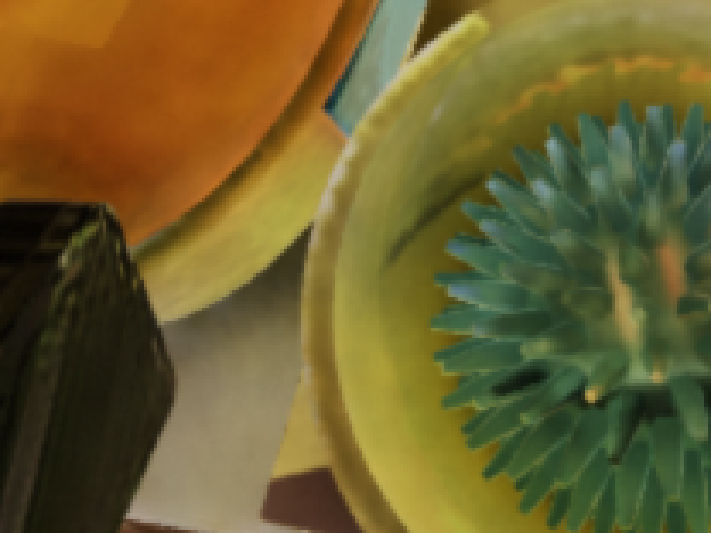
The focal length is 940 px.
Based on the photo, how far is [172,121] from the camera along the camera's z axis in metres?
0.084

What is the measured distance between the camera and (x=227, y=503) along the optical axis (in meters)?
0.117

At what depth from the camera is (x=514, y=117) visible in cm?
9.7

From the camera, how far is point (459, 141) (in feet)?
0.308

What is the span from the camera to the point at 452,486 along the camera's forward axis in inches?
3.64

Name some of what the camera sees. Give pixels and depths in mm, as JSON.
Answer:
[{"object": "spiky ball", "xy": [678, 391], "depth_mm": 80}]

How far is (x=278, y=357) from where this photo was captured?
11.8 cm

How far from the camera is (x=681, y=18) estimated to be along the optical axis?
3.23 inches

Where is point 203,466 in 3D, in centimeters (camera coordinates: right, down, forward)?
(-1.5, 2.2, 11.8)

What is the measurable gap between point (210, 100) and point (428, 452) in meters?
0.038

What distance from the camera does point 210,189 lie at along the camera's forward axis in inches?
3.68

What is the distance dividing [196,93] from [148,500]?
0.054m

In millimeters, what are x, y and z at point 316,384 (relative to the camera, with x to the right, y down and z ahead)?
(-2, 9, 78)
